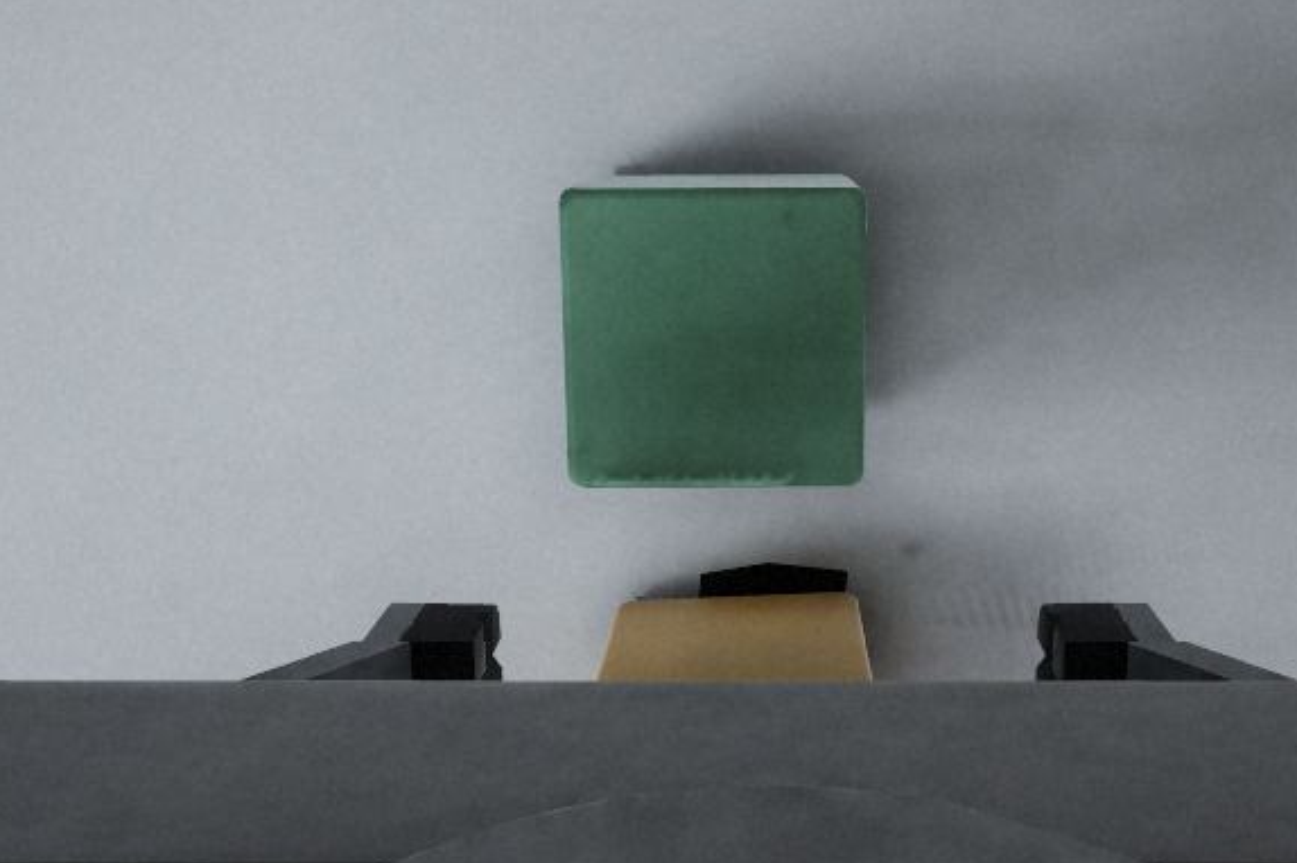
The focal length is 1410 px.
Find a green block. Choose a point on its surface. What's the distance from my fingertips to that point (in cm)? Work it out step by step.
Where the fingertips would meet: pixel (769, 649), depth ≈ 20.1 cm
Green block: pixel (751, 274), depth ≈ 21.6 cm
Ahead = object depth - fingertip depth = 21.6 - 20.1 = 1.5 cm
Right of the fingertips ≈ -0.3 cm
Down from the fingertips ≈ -5.5 cm
Straight-line distance = sqrt(ahead^2 + right^2 + down^2) = sqrt(1.5^2 + (-0.3)^2 + (-5.5)^2) = 5.7 cm
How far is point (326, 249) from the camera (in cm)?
26.3
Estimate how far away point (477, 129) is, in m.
0.26
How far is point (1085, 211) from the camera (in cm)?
26.2
